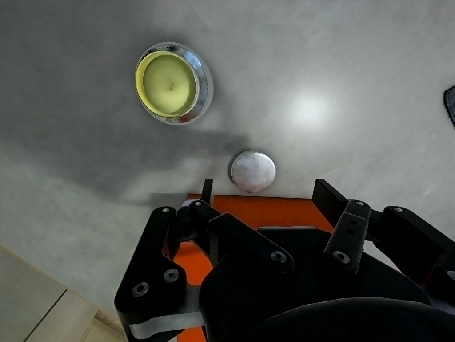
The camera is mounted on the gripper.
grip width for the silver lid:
2.5in.
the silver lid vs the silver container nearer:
The silver container.
